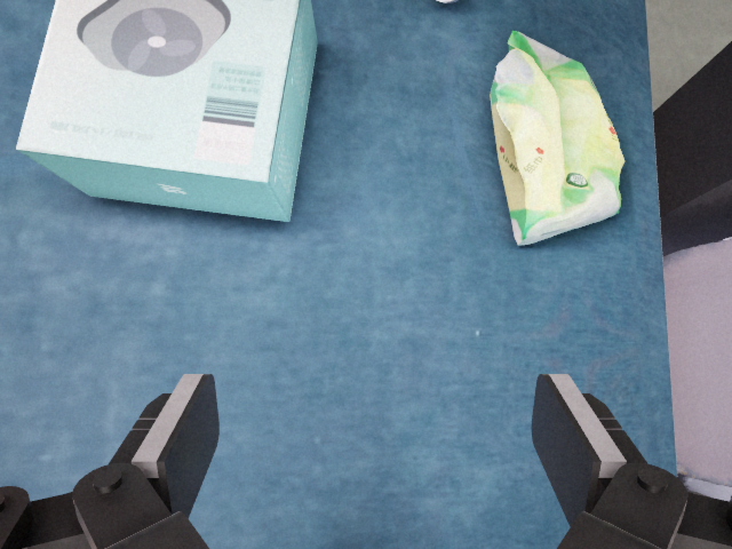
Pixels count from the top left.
> Which has more distance from the camera: the point at [566, 439] or the point at [251, 445]?
the point at [251, 445]
> Which has more distance from the camera: the point at [440, 17] or the point at [249, 190]?
the point at [440, 17]
> How far back from the lens is the point at [335, 419]? Roughly is fine. Write numbers in words.
forty-two centimetres
